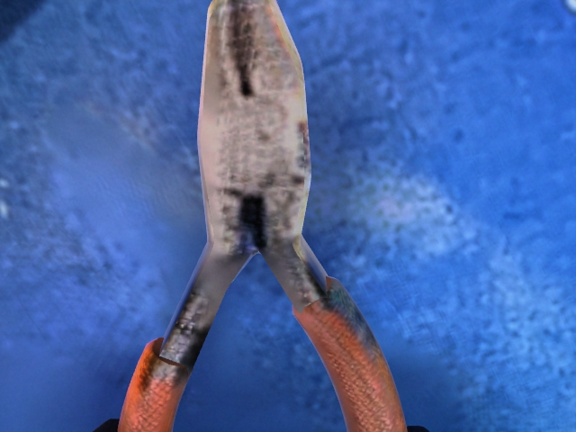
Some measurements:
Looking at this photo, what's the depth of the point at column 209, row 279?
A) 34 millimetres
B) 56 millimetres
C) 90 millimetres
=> C) 90 millimetres
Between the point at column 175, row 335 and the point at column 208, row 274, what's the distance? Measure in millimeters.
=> 11 millimetres
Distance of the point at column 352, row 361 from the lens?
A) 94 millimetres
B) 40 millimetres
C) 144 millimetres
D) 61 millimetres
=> A) 94 millimetres
